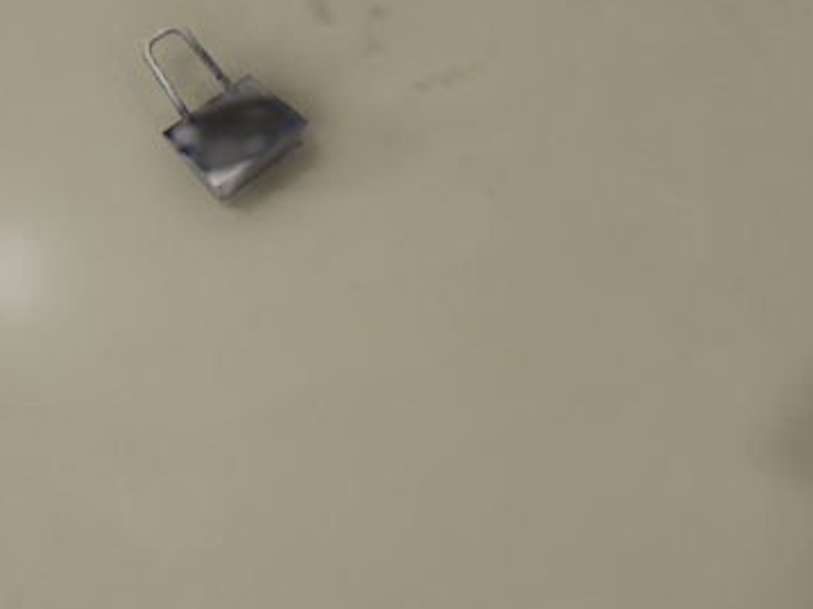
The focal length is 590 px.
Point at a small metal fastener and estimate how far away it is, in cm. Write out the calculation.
Pixel: (259, 132)
Opposite edges: (154, 31), (268, 169)
Size in the image = √((268 - 154)² + (169 - 31)²) = 179 px
Physical size ≈ 2.4 cm
Distance = focal length × physical size / size in the image = 590 × 2.4 / 179 = 7.9 cm
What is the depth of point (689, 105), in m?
0.103
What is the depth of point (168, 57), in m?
0.089
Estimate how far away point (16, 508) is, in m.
0.076
